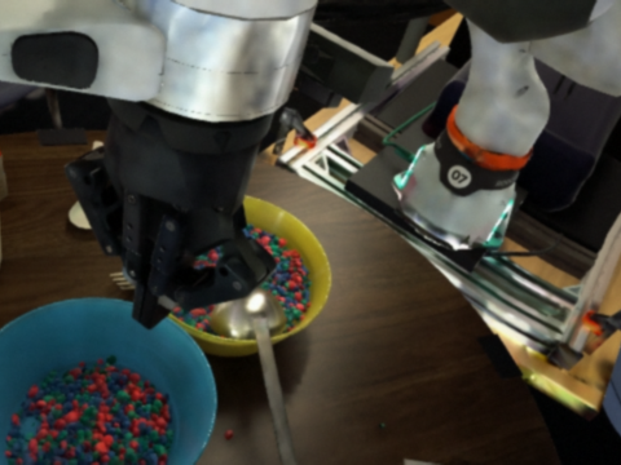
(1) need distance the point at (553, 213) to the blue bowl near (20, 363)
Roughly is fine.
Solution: around 0.88 metres
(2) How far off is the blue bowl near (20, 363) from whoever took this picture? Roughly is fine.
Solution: around 0.51 metres
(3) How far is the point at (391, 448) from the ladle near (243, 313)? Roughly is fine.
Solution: around 0.18 metres
